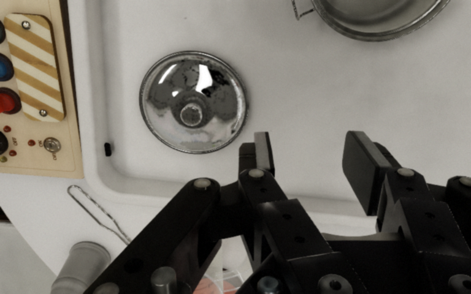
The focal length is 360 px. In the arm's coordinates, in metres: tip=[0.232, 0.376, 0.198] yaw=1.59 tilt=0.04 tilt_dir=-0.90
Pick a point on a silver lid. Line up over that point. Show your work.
Silver lid: pixel (210, 90)
Going straight down, the gripper lands at: (281, 70)
Gap right in the picture ~ -0.056 m
Gap up in the picture ~ -0.014 m
Picture right, in the arm's axes = (cos(yaw), sin(yaw)) = (cos(1.59), sin(1.59)) = (-0.019, 1.000)
Picture up, in the arm's axes = (-sin(yaw), cos(yaw)) = (-1.000, -0.019)
Move = gap right * picture right + gap up * picture up = -0.056 * (-0.019, 1.000) + (-0.014) * (-1.000, -0.019) = (0.015, -0.056) m
Target = tip + move = (0.232, 0.376) + (0.015, -0.056) = (0.247, 0.320) m
Distance to move = sqrt(0.015**2 + (-0.056)**2) = 0.058 m
Already lined up (within 0.02 m)? 0.058 >= 0.02, so no
